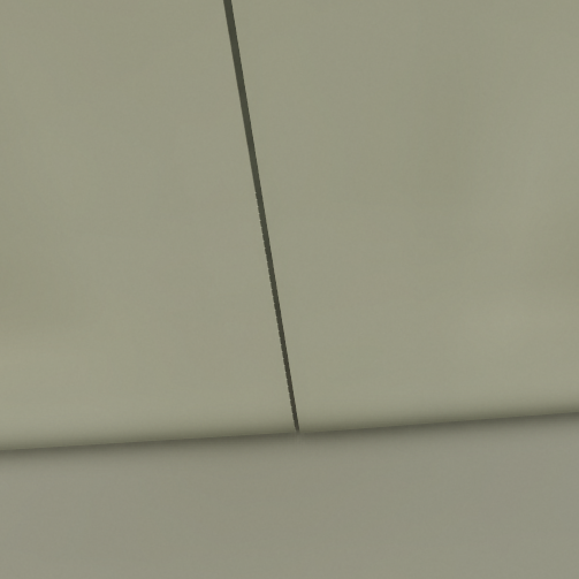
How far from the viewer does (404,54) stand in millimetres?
94

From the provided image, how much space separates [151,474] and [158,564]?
3.2 cm

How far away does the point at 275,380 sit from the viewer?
0.138 m

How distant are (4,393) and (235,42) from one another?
0.431 ft

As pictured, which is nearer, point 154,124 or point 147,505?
point 154,124

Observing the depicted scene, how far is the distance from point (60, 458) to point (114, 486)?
0.093ft

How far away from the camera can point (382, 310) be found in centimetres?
12.4

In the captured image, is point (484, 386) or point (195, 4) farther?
point (484, 386)

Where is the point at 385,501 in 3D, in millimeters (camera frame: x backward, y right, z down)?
(-121, 28, 62)

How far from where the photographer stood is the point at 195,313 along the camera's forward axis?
4.99 inches

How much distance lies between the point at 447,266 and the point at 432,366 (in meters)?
0.034

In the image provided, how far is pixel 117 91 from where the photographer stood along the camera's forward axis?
0.099m

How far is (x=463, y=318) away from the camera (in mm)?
124

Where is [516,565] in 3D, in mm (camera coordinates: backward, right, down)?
(-102, 56, 68)

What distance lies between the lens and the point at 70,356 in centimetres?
13.6

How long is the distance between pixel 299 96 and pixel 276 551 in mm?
114

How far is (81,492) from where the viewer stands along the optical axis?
0.138 metres

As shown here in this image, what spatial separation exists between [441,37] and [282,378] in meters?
0.098

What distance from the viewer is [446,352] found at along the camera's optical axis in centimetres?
13.0

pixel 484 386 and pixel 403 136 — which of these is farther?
pixel 484 386

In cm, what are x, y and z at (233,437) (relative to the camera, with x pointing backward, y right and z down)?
(-15.0, -2.0, 5.3)
